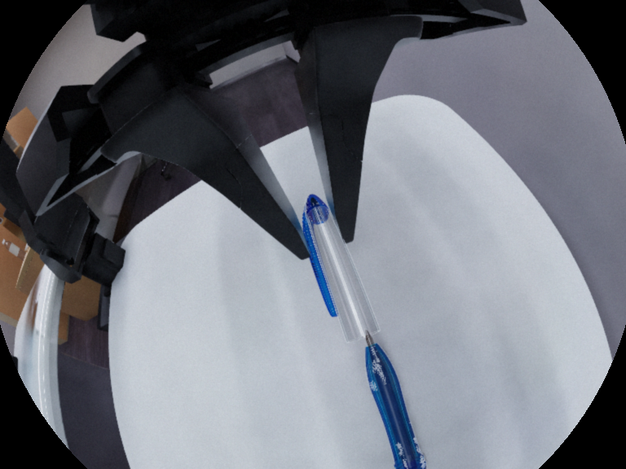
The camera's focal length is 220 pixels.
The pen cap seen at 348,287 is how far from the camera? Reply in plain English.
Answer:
The depth of the pen cap seen at 348,287 is 7.1 centimeters.
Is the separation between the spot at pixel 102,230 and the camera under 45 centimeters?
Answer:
No.
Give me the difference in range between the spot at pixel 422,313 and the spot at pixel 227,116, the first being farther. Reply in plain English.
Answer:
Depth-wise, the spot at pixel 422,313 exceeds the spot at pixel 227,116 by 5.2 centimeters.
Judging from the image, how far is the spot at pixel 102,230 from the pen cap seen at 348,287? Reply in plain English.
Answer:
Taking depth into account, the spot at pixel 102,230 and the pen cap seen at 348,287 are 187.1 centimeters apart.
